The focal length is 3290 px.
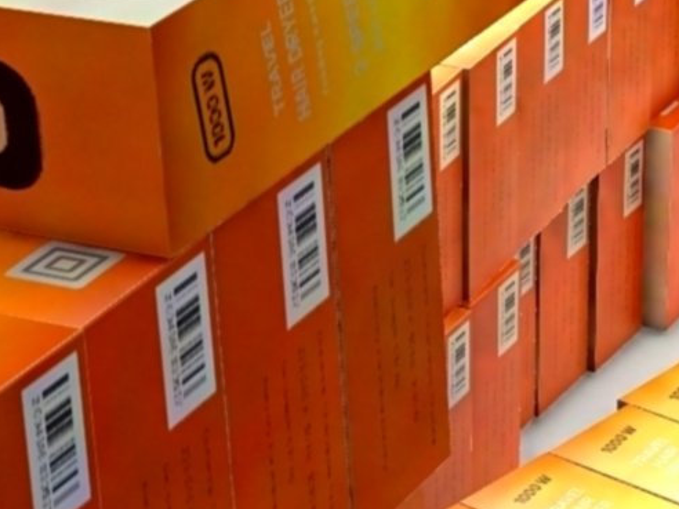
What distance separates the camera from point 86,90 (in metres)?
0.718

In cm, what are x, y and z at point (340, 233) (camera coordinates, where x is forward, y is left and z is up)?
(79.8, 0.0, 0.5)

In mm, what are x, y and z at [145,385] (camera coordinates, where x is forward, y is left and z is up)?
(725, 43, -29)

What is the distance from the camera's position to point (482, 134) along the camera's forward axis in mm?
1434

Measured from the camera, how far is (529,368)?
1.576 metres

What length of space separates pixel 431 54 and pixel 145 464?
5.86 inches

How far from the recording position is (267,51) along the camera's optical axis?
74.8 centimetres

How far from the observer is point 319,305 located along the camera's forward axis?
795mm

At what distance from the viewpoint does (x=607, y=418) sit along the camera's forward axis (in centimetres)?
135.4

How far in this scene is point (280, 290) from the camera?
776mm

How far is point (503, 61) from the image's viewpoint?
1441 millimetres

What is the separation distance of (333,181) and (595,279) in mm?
834
